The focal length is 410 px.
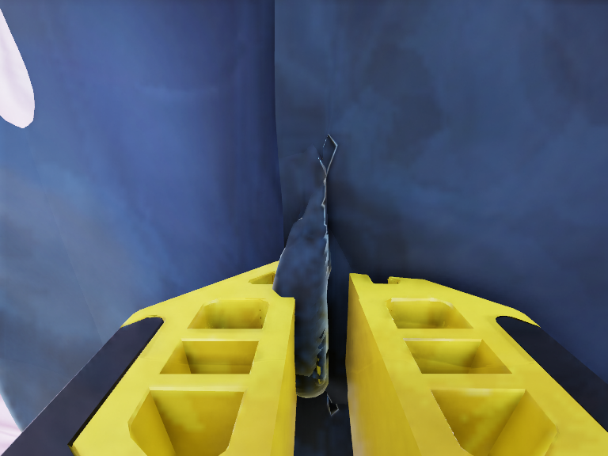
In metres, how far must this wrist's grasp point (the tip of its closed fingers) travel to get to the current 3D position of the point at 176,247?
0.062

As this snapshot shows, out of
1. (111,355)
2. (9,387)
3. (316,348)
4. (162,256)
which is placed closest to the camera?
(111,355)

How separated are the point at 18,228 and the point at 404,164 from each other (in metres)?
0.172

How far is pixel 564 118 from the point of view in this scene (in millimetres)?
64

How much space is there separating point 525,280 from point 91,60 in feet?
0.402

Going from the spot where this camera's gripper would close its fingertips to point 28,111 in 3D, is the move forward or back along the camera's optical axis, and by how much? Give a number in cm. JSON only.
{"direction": "forward", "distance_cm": 4.2}

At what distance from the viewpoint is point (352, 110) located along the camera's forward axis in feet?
0.220

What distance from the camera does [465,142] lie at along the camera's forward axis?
6.7 centimetres

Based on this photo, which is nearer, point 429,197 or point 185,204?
point 429,197

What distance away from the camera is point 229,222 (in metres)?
0.123

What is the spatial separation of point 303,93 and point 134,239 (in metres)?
0.097

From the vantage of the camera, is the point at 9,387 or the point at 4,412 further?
the point at 4,412

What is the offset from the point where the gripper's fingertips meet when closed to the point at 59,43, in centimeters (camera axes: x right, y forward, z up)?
(-7.4, 2.4, 6.5)

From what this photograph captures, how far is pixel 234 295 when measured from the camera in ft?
0.232

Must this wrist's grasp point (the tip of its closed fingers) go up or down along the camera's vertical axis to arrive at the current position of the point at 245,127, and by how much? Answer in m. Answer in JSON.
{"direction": "up", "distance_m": 0.038}

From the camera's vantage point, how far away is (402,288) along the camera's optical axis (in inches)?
2.89

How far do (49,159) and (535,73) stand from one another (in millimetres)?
147

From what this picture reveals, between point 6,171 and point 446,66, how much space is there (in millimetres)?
164

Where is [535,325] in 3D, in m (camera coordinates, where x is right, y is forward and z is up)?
(0.035, 0.061, -0.015)

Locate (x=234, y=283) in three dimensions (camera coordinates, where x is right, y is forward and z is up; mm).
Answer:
(-13, 76, -10)

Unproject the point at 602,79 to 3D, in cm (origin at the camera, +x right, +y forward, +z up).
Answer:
(4.4, 6.1, 2.2)

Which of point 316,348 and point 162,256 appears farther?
point 162,256

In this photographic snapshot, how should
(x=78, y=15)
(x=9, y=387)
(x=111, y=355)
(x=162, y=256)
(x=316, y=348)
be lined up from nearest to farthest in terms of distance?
(x=111, y=355)
(x=316, y=348)
(x=78, y=15)
(x=162, y=256)
(x=9, y=387)

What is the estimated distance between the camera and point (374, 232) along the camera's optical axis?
75 millimetres

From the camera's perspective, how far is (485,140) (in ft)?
0.219

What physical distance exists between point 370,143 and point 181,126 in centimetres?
6.6

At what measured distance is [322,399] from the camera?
10.0 cm
